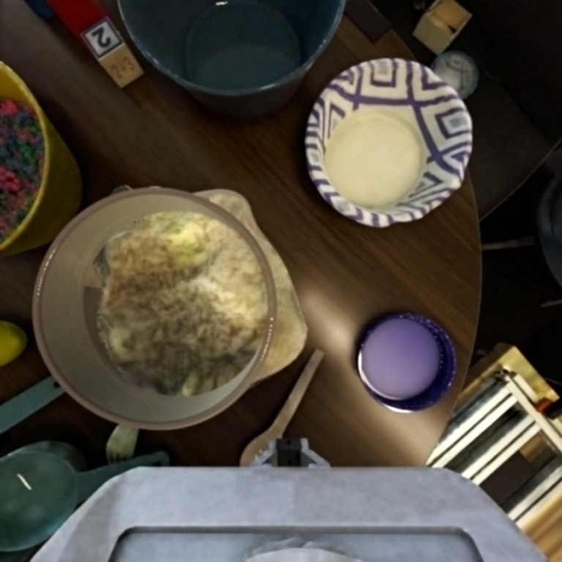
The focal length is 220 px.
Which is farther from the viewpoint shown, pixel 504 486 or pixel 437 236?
pixel 504 486

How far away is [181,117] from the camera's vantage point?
23.4 centimetres

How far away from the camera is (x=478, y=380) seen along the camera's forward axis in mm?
481

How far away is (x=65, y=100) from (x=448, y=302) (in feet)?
1.484

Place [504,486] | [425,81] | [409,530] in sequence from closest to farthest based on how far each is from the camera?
[409,530], [425,81], [504,486]

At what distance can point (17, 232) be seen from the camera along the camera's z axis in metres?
0.167

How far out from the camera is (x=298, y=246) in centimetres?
23.3

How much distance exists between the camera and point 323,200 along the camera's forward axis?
23.4 cm

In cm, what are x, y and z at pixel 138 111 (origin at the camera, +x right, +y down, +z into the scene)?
(-14.9, -17.7, 23.3)

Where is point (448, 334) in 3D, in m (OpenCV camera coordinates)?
(0.176, 0.056, 0.234)

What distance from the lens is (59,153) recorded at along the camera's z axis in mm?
185

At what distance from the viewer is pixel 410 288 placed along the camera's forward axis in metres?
0.234

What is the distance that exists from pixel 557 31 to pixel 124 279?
1456 mm

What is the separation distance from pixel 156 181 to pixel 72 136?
99mm

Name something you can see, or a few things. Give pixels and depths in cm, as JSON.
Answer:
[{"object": "purple lid", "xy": [394, 349], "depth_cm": 23.0}, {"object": "yellow bowl", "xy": [50, 219], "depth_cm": 19.1}, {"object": "spoon", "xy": [263, 439], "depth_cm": 22.7}, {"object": "patterned bowl", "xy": [404, 113], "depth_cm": 22.6}]

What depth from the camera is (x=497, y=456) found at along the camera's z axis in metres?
0.443

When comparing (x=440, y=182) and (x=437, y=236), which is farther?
(x=437, y=236)

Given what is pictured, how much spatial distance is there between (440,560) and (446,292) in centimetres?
20.9
